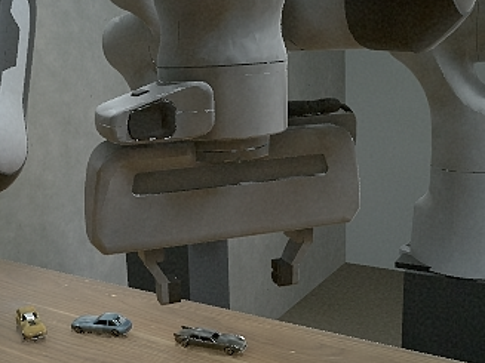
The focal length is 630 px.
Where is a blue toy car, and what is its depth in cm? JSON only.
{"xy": [122, 323], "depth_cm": 72.7}
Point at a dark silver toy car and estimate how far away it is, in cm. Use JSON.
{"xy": [209, 340], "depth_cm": 67.4}
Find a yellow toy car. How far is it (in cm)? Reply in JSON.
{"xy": [36, 328], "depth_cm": 73.1}
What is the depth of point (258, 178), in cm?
43.7
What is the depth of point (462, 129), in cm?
80.7
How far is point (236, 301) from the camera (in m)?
2.45
